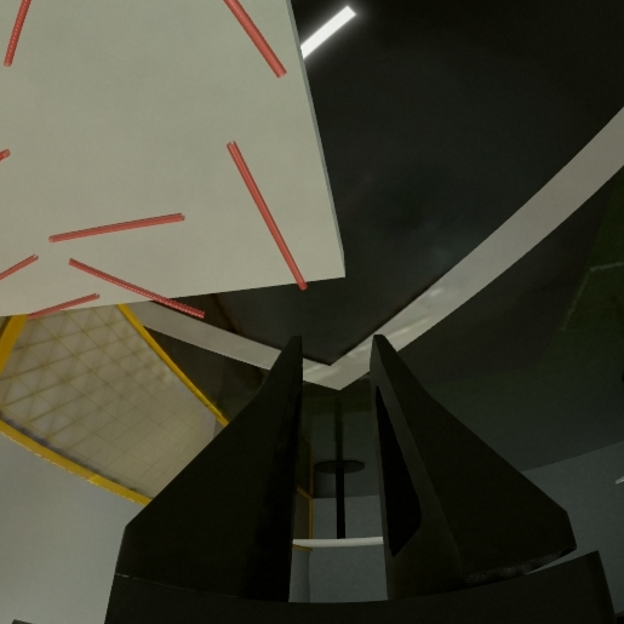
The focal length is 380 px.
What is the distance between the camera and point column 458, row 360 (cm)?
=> ~185.0 cm
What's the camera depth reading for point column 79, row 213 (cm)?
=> ~23.3 cm
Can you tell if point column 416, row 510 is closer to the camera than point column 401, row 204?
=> yes
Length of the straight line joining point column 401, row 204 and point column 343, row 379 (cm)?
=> ~112.2 cm
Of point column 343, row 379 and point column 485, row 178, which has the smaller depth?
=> point column 485, row 178
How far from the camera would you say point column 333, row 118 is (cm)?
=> ~89.5 cm
